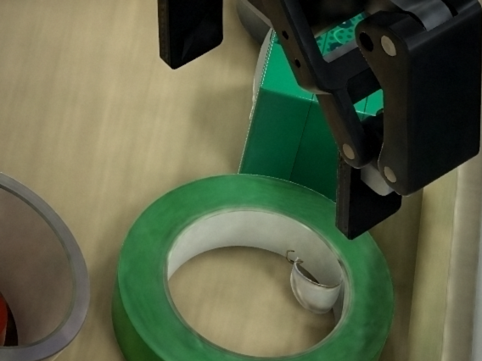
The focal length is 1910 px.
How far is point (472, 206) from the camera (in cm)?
77.6
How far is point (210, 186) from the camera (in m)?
0.829
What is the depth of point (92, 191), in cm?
84.9
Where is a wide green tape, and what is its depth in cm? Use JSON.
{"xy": [357, 313], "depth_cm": 80.1}
